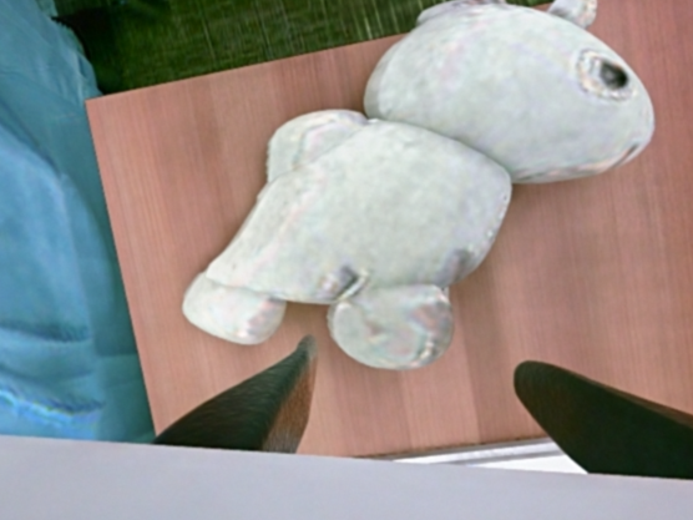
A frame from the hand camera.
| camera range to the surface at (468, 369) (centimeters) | 23 |
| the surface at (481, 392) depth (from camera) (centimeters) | 24 |
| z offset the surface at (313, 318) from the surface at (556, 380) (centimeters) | 12 |
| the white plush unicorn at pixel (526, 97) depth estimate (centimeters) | 15 |
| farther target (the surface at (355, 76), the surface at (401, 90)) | surface at (355, 76) |
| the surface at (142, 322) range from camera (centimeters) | 24 |
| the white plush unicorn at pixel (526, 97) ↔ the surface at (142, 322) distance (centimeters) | 26 |
